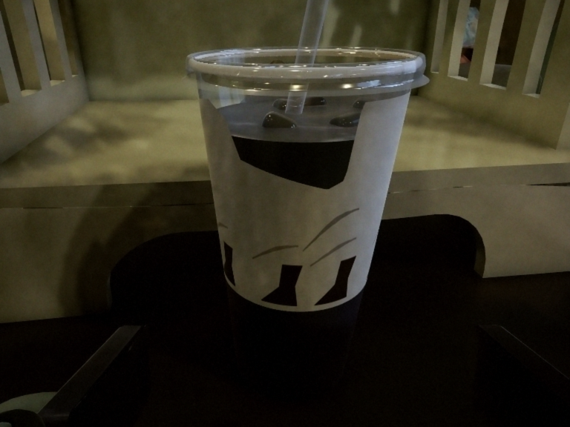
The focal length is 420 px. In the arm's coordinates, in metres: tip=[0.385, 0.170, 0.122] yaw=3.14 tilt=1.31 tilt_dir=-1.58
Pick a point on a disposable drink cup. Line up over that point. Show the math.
Disposable drink cup: pixel (284, 298)
Where the gripper would land: below the picture
Gap right in the picture ≈ -0.006 m
Gap up in the picture ≈ 0.042 m
Picture right, in the arm's axes = (cos(yaw), sin(yaw)) = (cos(3.14), sin(3.14)) = (-1.000, 0.002)
Picture up, in the arm's axes = (-sin(yaw), cos(yaw)) = (-0.002, -1.000)
Move = gap right × picture right + gap up × picture up = -0.006 × (-1.000, 0.002) + 0.042 × (-0.002, -1.000) = (0.006, -0.042) m
Goal = tip + move = (0.385, 0.170) + (0.006, -0.042) = (0.391, 0.128) m
Length of the move = √(0.006² + (-0.042)²) = 0.042 m
Lined up before moving (within 0.02 m)? 0.042 ≥ 0.02, so no
